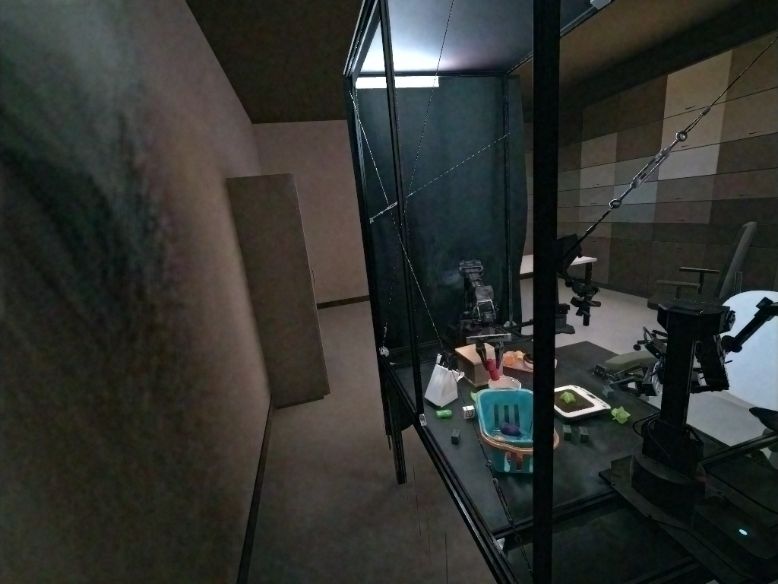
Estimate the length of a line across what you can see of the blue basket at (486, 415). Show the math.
Actual size ≈ 26.0 cm
Edges: (504, 386), (504, 472)
Size in the image = 472 − 386 = 86 px
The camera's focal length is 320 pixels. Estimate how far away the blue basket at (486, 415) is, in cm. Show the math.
Distance = focal length × actual size / size in the image = 320 × 26.0 / 86 = 96.7 cm
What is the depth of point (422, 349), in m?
1.69
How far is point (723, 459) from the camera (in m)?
0.84
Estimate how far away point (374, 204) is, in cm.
151.5
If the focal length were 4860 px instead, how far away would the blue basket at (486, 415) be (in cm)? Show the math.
Distance = focal length × actual size / size in the image = 4860 × 26.0 / 86 = 1469.3 cm
